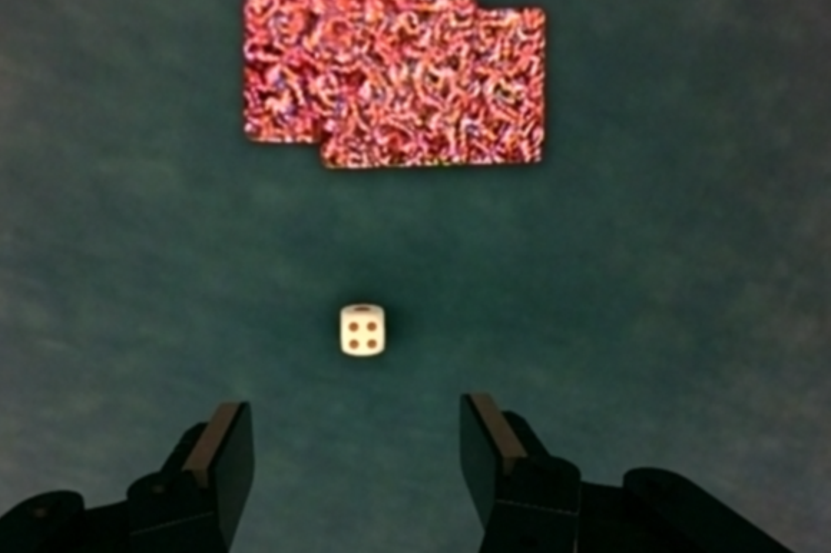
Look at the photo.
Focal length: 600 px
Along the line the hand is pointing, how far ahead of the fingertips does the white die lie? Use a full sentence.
The along-axis distance from the fingertips to the white die works out to 84 mm.

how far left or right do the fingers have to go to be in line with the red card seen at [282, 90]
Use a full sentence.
The lateral offset of the red card seen at [282, 90] from the gripper fingertips is 27 mm to the left.

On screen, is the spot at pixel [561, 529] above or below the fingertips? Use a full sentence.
In the picture, the spot at pixel [561, 529] is below the fingertips.

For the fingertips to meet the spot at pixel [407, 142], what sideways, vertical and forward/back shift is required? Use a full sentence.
For the tool tip to get to the spot at pixel [407, 142], move it 21 mm to the right, 77 mm up and 96 mm forward.

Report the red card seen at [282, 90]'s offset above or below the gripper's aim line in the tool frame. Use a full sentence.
In the end effector frame, the vertical misalignment between the approach axis and the red card seen at [282, 90] is 96 mm up.

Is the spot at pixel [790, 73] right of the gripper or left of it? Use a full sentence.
Relative to my fingers, the spot at pixel [790, 73] is on my right.

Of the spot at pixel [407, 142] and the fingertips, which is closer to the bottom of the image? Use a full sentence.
The fingertips are closer to the bottom edge than the spot at pixel [407, 142].

